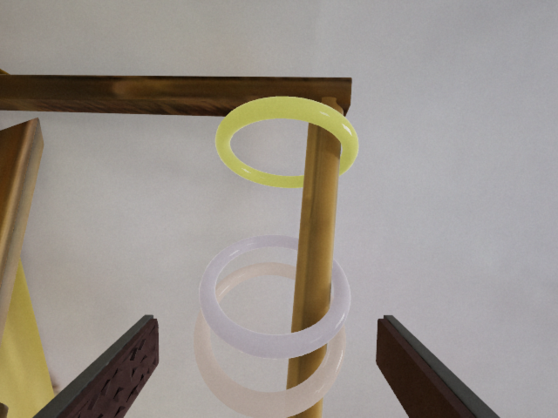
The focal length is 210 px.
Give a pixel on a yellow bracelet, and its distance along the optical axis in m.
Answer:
(314, 114), 0.081 m

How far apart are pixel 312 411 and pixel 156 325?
0.08 metres

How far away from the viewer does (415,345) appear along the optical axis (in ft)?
0.23

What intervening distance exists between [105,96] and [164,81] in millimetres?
35

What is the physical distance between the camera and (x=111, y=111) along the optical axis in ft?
0.41

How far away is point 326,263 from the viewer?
0.10m

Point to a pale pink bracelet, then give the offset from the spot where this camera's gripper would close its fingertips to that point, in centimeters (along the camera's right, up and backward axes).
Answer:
(208, 363), offset (-2.4, -1.0, 0.0)

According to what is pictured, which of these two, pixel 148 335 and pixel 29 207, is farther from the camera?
pixel 29 207

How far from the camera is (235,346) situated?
7.7 centimetres

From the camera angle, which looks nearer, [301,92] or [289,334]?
[289,334]

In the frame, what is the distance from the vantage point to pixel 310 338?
0.256 ft

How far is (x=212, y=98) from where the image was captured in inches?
4.36

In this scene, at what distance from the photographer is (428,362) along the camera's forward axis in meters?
0.06

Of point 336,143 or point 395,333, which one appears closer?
point 395,333

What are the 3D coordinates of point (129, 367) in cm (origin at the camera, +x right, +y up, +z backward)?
(-4.8, -5.0, -6.6)

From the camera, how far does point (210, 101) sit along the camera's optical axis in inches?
4.37

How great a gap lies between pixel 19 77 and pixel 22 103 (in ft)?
0.04

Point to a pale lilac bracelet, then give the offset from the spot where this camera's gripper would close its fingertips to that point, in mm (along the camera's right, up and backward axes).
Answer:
(305,338), offset (14, 6, 8)

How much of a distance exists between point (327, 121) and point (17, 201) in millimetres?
206

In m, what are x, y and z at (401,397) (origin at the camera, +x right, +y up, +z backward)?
(0.040, -0.061, -0.071)
